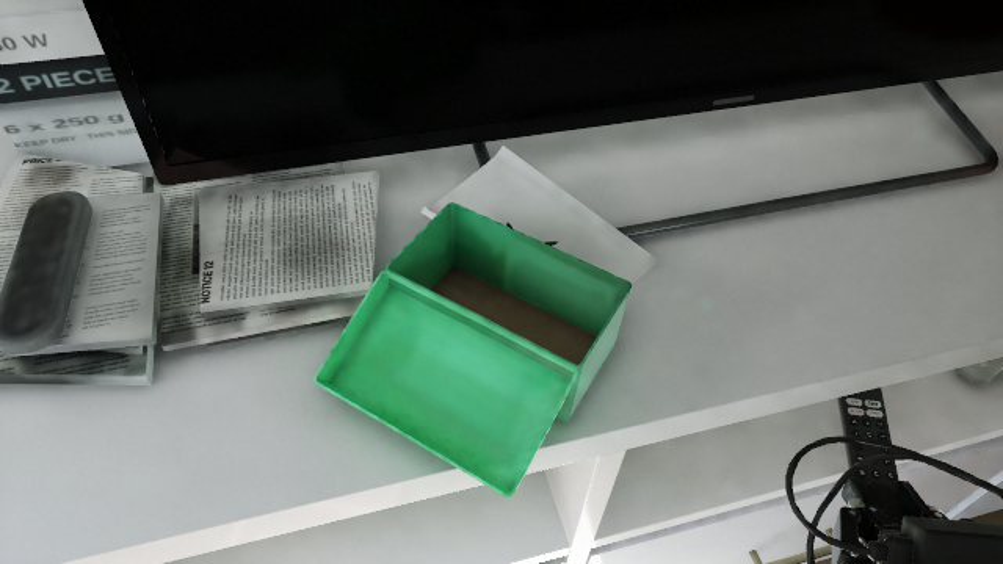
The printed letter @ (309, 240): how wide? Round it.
5 in.
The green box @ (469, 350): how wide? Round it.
6 in.
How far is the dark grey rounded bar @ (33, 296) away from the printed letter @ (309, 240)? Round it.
7 in.
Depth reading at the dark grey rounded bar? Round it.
17 in.
